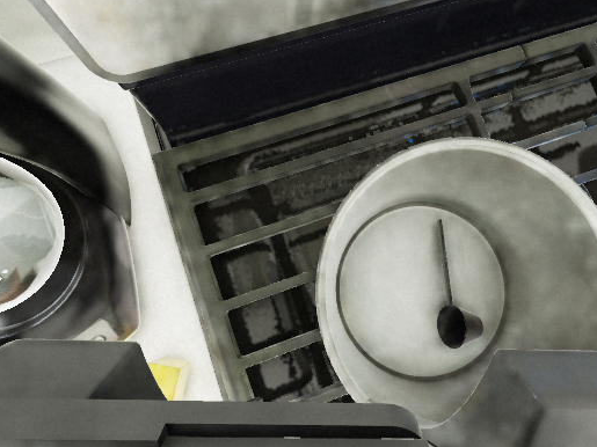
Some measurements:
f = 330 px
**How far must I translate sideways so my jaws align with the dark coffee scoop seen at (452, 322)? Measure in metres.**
Something like 0.12 m to the right.

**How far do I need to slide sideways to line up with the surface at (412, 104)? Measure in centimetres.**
Should be 10 cm to the right.

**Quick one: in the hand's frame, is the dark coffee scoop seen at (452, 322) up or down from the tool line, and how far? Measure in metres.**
Shift 0.05 m down.

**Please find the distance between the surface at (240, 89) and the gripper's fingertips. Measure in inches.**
My estimate: 11 in.

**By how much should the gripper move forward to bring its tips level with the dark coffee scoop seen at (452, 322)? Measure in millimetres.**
About 127 mm.

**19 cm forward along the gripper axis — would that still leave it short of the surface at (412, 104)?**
yes

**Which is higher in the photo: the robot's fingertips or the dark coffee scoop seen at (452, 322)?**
The dark coffee scoop seen at (452, 322) is higher in the photo.

